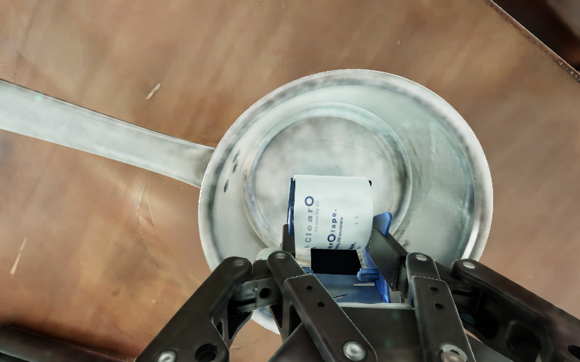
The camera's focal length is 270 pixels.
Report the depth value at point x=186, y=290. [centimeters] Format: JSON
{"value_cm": 24.3}
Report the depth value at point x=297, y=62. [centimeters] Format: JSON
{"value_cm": 19.8}
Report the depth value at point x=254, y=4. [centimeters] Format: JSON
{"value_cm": 18.9}
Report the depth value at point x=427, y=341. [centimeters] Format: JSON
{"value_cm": 7.2}
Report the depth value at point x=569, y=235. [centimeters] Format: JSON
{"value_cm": 23.4}
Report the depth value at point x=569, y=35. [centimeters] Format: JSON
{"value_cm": 23.5}
